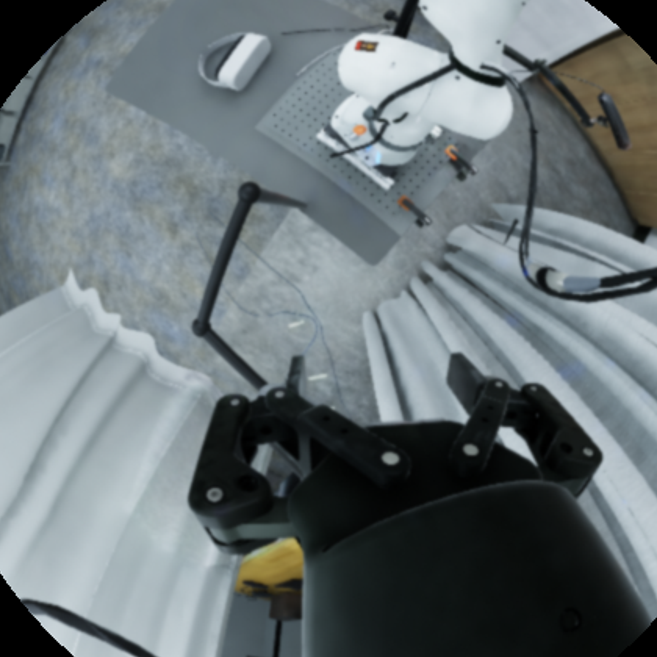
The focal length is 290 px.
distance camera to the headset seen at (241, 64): 50.1 cm
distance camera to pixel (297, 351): 176.5 cm
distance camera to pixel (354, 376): 181.6 cm
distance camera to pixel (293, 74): 58.1 cm
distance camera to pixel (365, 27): 50.2 cm
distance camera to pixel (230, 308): 167.8 cm
